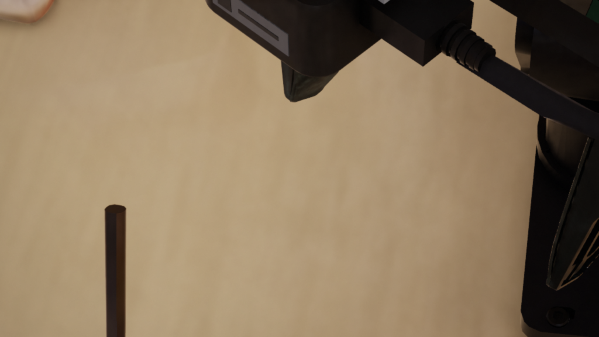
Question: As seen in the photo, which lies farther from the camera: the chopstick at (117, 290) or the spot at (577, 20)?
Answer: The chopstick at (117, 290)

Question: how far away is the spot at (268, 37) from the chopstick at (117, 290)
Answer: Roughly 146 millimetres

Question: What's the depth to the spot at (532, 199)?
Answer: Roughly 639 millimetres

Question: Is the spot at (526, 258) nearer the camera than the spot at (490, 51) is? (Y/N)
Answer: N

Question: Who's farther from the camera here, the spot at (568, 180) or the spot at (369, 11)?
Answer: The spot at (568, 180)

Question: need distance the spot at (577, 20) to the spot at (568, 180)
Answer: Roughly 296 millimetres

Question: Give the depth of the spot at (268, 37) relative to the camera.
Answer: Roughly 328 millimetres

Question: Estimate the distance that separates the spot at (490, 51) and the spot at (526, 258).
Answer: Roughly 325 millimetres

